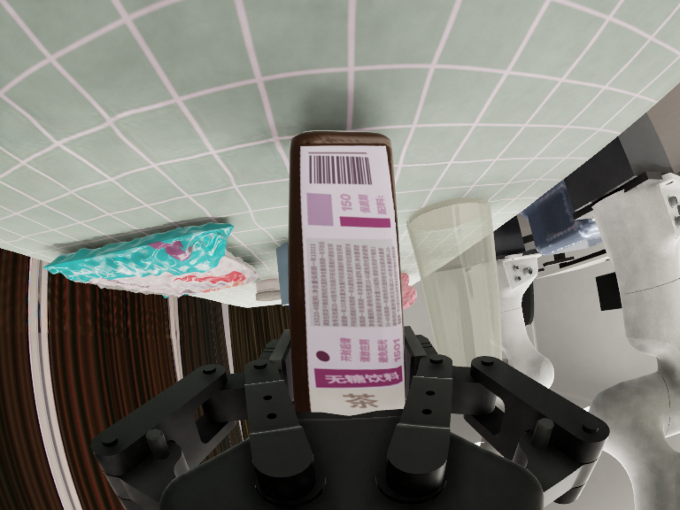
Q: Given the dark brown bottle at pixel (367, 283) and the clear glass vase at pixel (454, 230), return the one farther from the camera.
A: the clear glass vase
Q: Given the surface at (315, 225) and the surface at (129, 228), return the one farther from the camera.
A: the surface at (129, 228)
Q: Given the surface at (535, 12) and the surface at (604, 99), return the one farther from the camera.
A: the surface at (604, 99)
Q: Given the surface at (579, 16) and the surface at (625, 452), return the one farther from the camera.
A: the surface at (625, 452)
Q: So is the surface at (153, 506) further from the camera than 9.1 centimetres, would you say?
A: no
